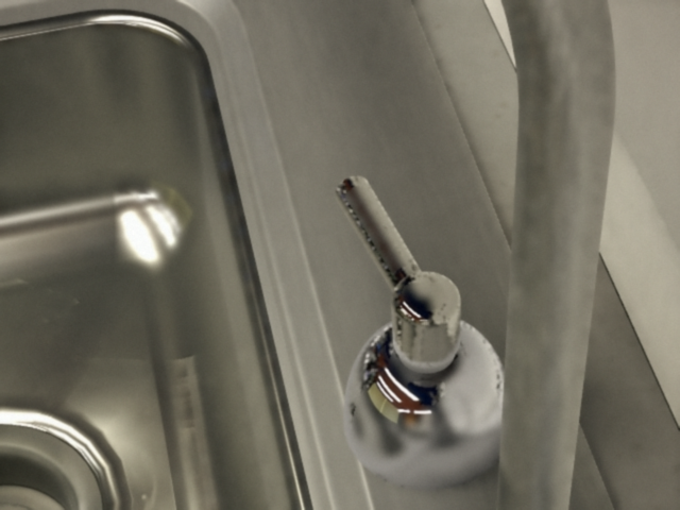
Input: depth from camera for the faucet spout at pixel (574, 170)
Report lengths in centimeters.
Output: 25.8 cm
Input: Depth reading at point (324, 64)? Report lengths in centimeters.
Output: 61.4 cm
Input: Give the depth of the faucet handle at pixel (412, 288) relative to the camera. Report lengths in centimeters.
Output: 43.9 cm
Input: Say the depth of point (241, 497). Report lengths in centimeters.
Output: 60.9 cm
Input: Calculate the distance from the faucet spout at pixel (574, 170) to point (335, 206). Report lengths in centimeters.
Output: 30.2 cm
Input: Length of the straight line joining the faucet handle at pixel (412, 288) and point (20, 184)? Report lengths in centimeters.
Output: 33.1 cm
Input: Point (20, 184) is it farther from camera than point (661, 462)?
Output: yep
Input: Which object has the greater depth, point (335, 206) or point (678, 363)?
Output: point (335, 206)
